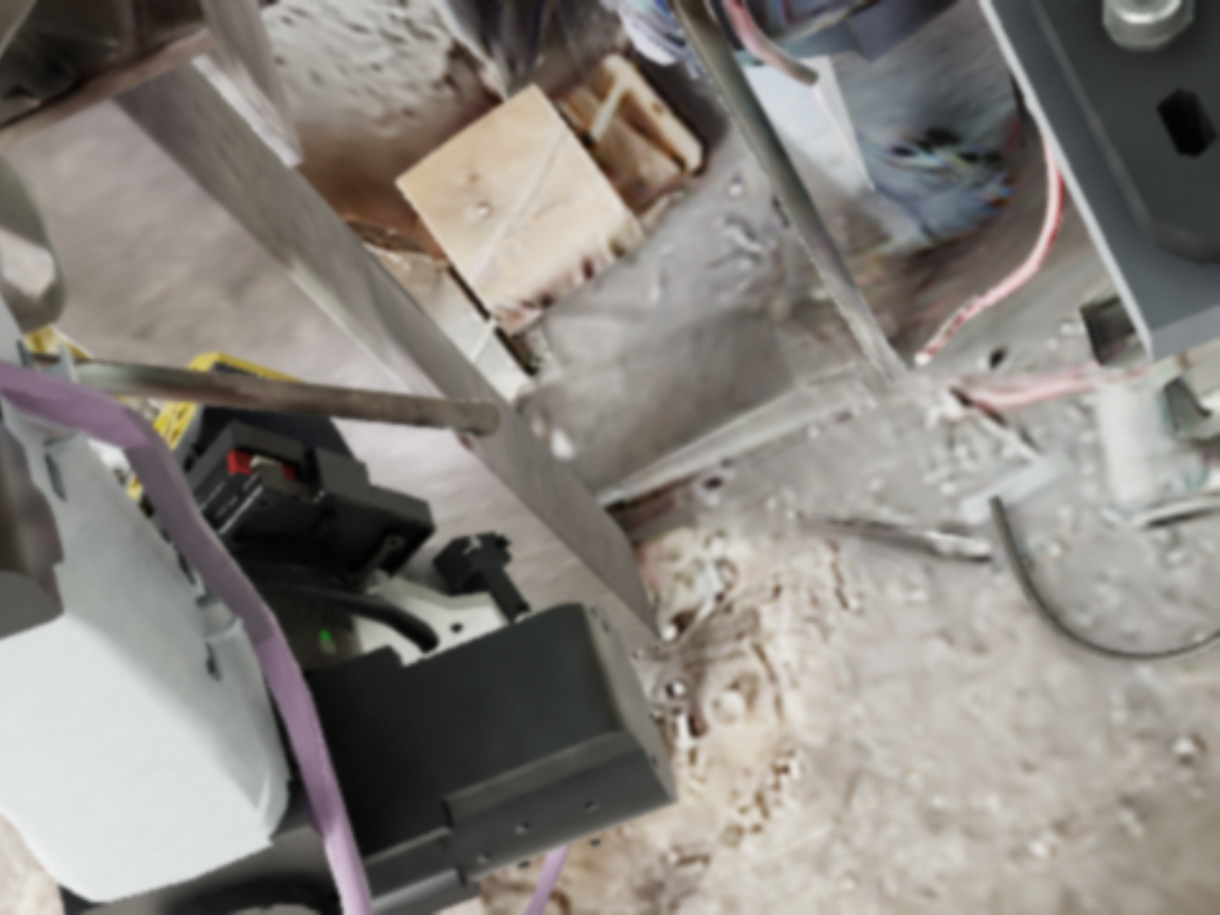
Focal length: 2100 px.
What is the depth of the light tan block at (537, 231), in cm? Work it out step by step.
True size ≈ 13.1 cm
Opposite edges: (465, 129), (579, 289)
Size in pixels = √((579 - 465)² + (289 - 129)²) = 196 px
Depth = focal length × true size / size in pixels = 2100 × 13.1 / 196 = 140.4 cm
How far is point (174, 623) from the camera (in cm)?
39.0
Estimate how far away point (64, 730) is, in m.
0.381
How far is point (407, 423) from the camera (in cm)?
64.8
